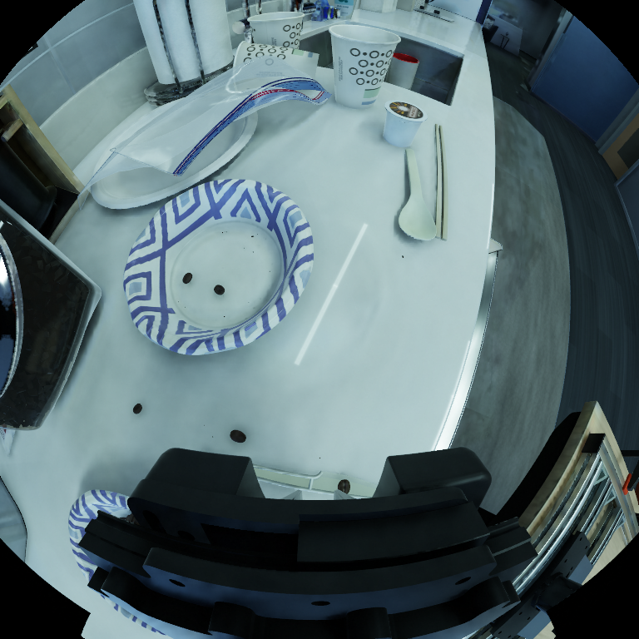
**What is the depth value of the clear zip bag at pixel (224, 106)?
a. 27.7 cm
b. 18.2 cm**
b.

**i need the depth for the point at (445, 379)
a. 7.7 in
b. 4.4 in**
a.

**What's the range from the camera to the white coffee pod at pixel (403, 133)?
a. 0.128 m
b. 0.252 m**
b.

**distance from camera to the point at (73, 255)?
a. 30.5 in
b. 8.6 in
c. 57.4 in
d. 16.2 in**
b.

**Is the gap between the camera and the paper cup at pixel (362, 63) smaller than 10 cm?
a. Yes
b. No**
b.

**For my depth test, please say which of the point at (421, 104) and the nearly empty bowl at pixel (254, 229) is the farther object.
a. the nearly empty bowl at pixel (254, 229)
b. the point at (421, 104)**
b.

